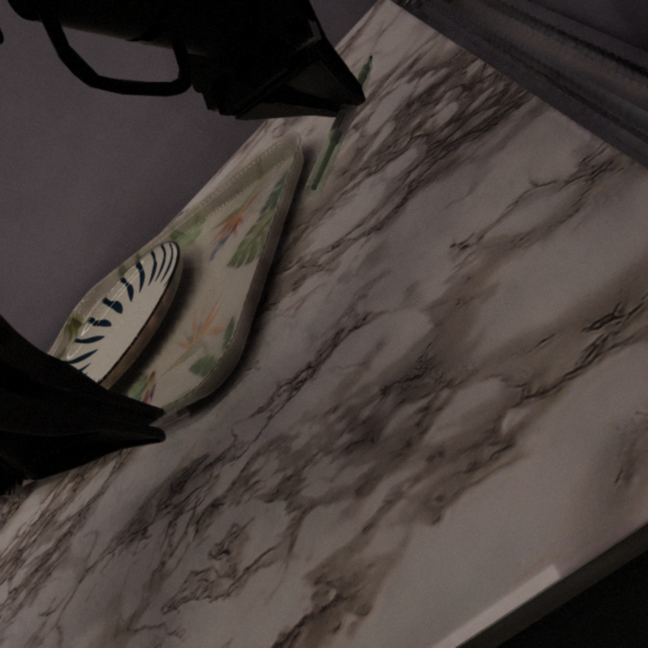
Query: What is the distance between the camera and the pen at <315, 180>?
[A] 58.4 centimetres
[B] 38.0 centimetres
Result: B
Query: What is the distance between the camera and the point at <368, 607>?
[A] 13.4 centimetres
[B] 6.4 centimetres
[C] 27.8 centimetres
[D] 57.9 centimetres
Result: C
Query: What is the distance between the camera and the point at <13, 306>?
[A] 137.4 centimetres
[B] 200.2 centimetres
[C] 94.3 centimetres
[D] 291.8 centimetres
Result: C
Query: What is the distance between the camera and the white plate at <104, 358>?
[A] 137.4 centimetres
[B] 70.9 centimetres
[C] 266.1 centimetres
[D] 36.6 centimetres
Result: B
